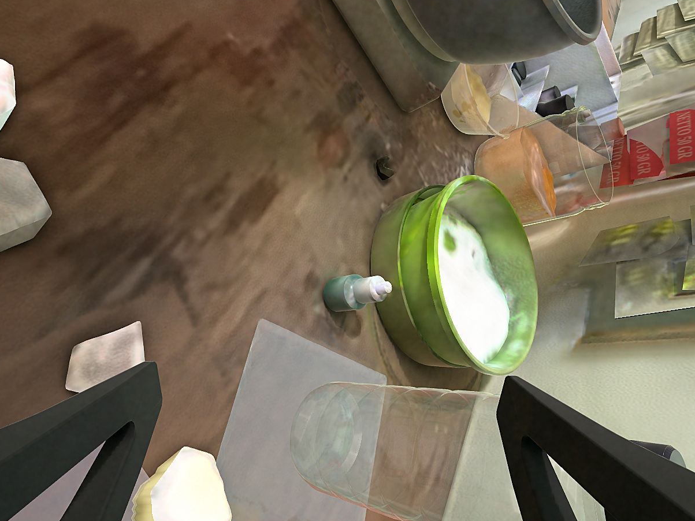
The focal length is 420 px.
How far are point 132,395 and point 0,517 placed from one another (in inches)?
1.39

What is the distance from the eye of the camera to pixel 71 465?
0.075 meters

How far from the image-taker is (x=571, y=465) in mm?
81

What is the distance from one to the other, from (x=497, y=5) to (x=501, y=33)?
2.3 cm

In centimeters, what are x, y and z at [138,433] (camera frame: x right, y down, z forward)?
(-4.9, 4.0, 9.9)

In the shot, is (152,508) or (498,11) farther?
(498,11)

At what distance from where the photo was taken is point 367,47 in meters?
0.365

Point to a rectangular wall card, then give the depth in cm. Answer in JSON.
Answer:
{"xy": [670, 268], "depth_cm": 34.8}

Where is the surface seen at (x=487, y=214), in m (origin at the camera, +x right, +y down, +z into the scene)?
(0.129, -0.043, 0.389)

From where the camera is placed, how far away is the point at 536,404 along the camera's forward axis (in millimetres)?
93

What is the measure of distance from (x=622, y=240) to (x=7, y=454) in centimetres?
45.8

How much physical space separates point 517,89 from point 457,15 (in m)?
0.286

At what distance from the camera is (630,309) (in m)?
0.344

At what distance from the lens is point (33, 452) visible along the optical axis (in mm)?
66

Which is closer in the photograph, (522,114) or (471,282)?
(471,282)

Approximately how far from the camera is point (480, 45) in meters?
0.312

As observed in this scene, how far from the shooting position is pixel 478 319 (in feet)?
1.153

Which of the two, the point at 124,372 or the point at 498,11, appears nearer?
the point at 124,372
